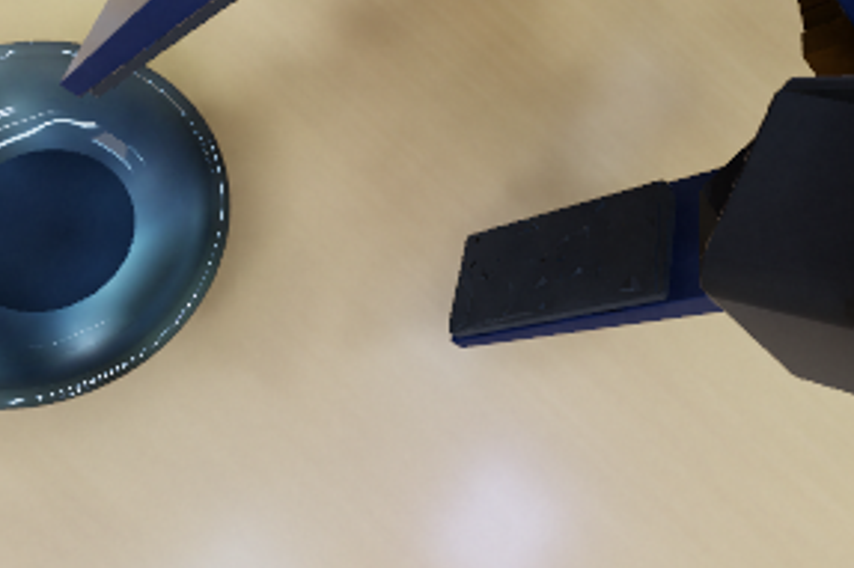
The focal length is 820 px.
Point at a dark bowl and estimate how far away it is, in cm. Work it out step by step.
Location: (22, 203)
Endpoints: (22, 41), (22, 409)
Size in the image = 409 - 41 = 368 px
Actual size ≈ 9.0 cm
Distance from the camera = focal length · actual size / size in the image = 820 · 9.0 / 368 = 20.1 cm
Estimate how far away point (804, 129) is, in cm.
7.5
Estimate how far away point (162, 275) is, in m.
0.21
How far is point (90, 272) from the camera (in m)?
0.21
